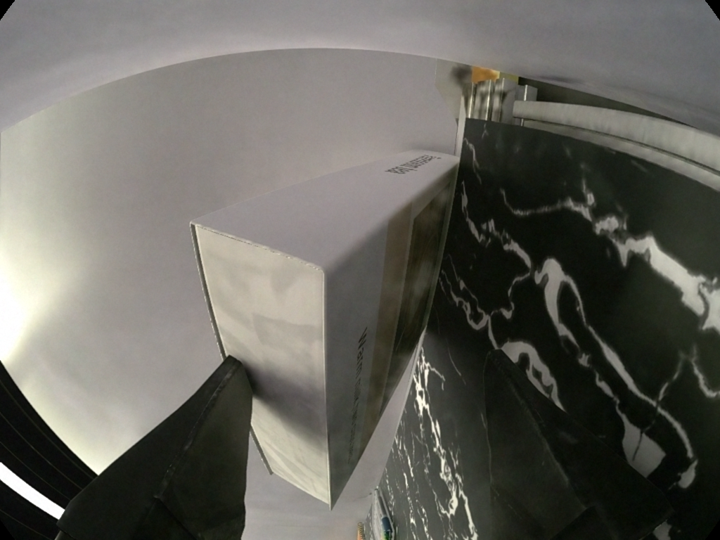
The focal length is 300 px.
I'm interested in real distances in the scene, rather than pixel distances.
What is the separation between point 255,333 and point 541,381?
0.116 metres

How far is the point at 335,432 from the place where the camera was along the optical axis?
8.9cm

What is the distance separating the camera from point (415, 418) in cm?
29.0

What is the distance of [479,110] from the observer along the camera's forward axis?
19.3cm

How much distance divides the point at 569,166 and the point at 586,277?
43 millimetres

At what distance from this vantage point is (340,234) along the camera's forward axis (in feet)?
0.225

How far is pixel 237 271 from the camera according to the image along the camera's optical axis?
68 millimetres

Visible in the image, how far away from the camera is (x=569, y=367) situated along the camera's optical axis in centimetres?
9.2

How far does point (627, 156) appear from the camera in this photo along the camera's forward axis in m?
0.064

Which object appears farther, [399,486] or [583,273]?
[399,486]

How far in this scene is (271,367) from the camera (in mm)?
80

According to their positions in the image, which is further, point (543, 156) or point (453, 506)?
point (453, 506)

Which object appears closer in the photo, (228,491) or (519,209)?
(228,491)

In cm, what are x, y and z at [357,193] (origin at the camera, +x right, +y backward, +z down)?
(-0.1, -10.3, -2.7)

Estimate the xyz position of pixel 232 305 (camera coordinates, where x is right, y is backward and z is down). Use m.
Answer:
(-0.034, -0.076, 0.010)

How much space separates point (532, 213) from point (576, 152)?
3.8 centimetres

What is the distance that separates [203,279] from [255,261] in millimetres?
26
